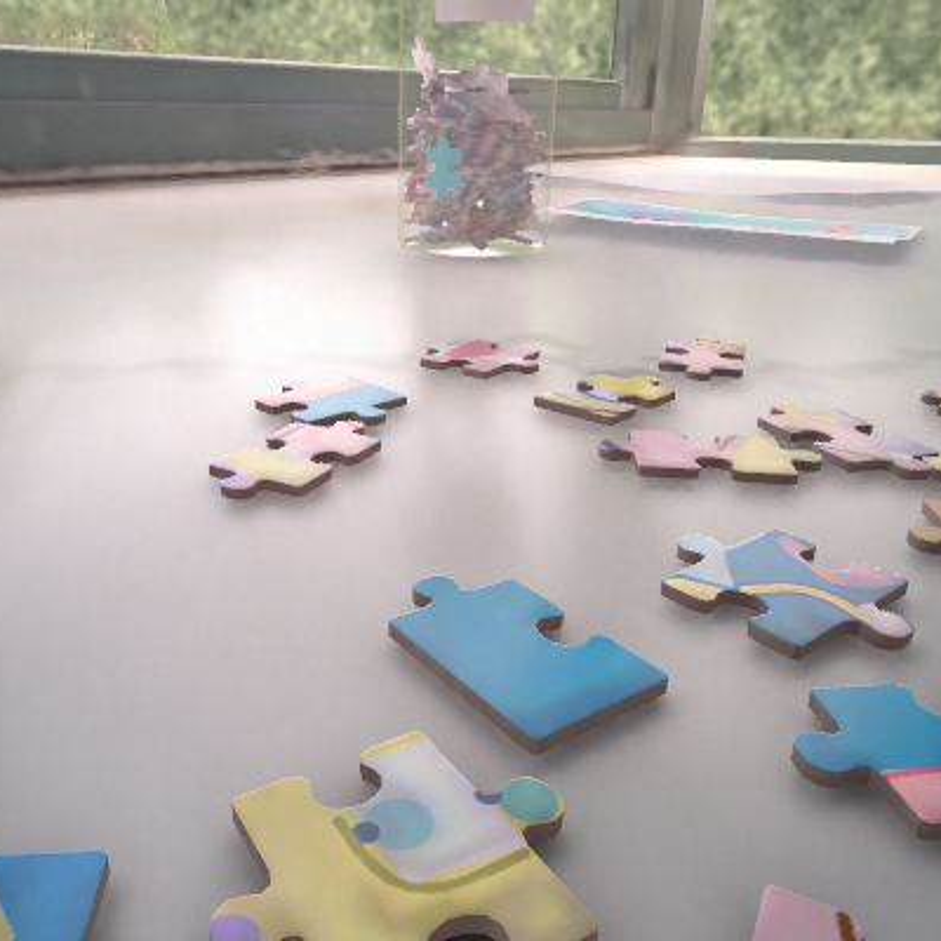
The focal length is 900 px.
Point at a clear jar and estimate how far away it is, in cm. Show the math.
Location: (474, 102)
Endpoints: (399, 126), (554, 128)
Apparent size = √((554 − 399)² + (128 − 126)²) = 155 px
Actual size ≈ 5.1 cm
Depth = focal length × actual size / apparent size = 900 × 5.1 / 155 = 29.6 cm
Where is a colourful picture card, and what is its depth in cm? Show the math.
Location: (768, 224)
Endpoints: (557, 205), (910, 237)
Apparent size = √((910 − 557)² + (237 − 205)²) = 354 px
Actual size ≈ 15.0 cm
Depth = focal length × actual size / apparent size = 900 × 15.0 / 354 = 38.1 cm
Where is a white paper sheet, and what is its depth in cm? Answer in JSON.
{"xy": [751, 184], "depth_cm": 59.9}
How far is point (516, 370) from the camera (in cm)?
16.6
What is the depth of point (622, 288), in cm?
25.0
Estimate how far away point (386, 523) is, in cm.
10.6
